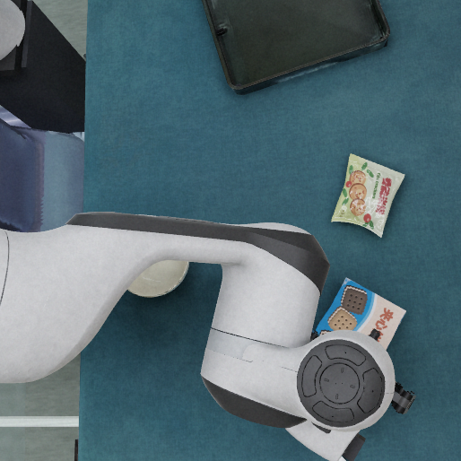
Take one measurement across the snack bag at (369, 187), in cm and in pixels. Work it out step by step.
Actual size ~ 10.1 cm
Endpoints: (357, 224), (377, 164)
Size in pixels = sqrt((377 - 357)**2 + (224 - 164)**2) = 63 px
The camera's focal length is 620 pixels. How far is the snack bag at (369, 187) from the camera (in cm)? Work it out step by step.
Depth = focal length * actual size / size in pixels = 620 * 10.1 / 63 = 99.4 cm
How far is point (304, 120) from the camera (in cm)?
103.3
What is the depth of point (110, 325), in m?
0.998
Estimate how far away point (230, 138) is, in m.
1.046
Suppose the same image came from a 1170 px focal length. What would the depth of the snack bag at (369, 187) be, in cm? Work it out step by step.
Depth = focal length * actual size / size in pixels = 1170 * 10.1 / 63 = 187.6 cm
